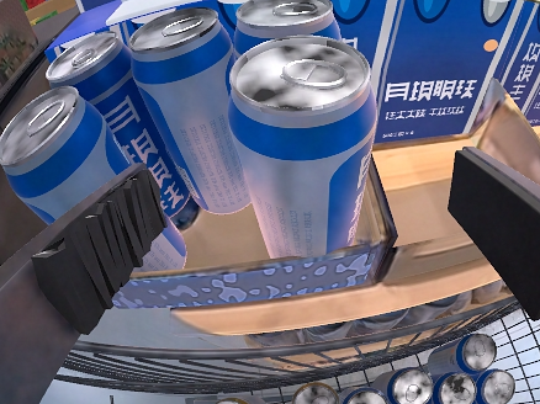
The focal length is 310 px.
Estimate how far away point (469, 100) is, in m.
0.275
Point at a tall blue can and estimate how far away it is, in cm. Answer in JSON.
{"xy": [310, 117], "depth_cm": 10.2}
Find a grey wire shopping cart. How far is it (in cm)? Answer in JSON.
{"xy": [261, 351], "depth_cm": 18.8}
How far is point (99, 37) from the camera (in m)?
0.173
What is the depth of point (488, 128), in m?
0.272
